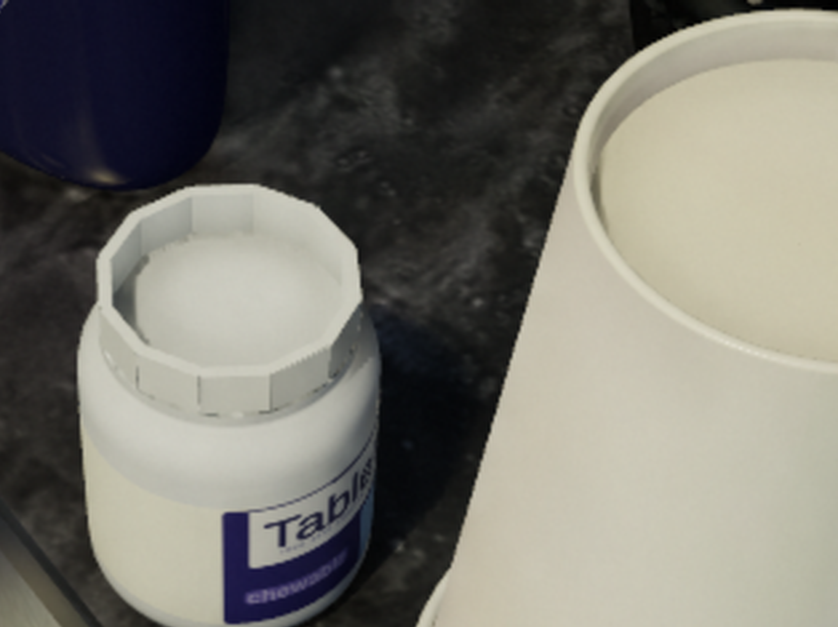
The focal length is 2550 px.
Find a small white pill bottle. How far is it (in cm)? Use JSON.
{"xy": [252, 348], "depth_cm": 39.1}
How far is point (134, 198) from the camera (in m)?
0.488
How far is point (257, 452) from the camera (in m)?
0.386
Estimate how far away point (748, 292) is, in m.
0.286
